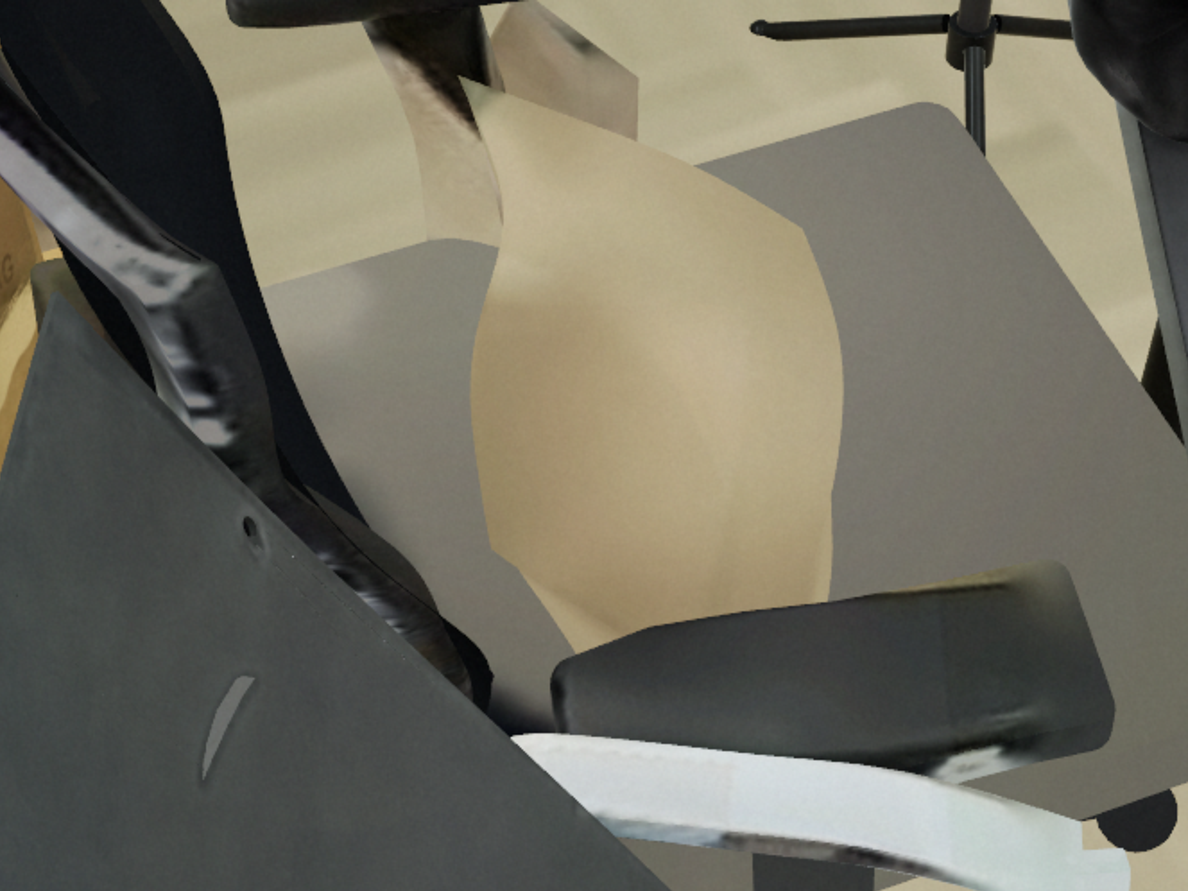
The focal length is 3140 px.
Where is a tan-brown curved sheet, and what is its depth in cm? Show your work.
Pixel: (669, 368)
Endpoints: (477, 329), (834, 317)
Apparent span = √((834 − 477)² + (329 − 317)²) = 357 px
Real span ≈ 18.1 cm
Distance = focal length × real span / apparent span = 3140 × 18.1 / 357 = 159.2 cm
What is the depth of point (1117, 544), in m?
1.653
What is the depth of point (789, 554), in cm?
150.3
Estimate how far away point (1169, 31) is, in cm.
140.9
